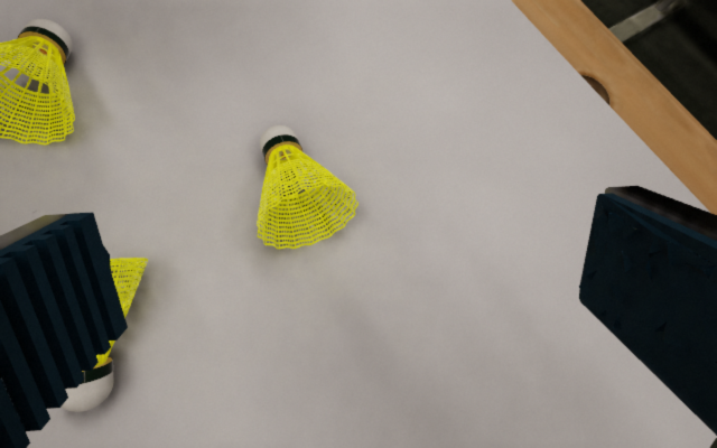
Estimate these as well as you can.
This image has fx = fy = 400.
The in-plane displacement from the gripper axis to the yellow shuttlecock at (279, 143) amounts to 4.3 centimeters left and 1.1 centimeters down.
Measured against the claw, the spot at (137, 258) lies left.
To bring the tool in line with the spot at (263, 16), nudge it left.
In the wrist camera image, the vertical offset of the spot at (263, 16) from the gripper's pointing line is 7.4 centimeters up.
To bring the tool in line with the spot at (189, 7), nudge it left.
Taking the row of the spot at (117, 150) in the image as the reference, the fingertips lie below it.
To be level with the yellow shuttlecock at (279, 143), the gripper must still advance 19.6 centimeters.
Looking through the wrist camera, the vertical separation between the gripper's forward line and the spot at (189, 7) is 8.0 centimeters up.
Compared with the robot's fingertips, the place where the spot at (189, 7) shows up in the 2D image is higher.
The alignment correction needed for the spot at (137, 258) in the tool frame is 12.7 centimeters left and 7.3 centimeters down.
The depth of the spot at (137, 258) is 24.2 centimeters.
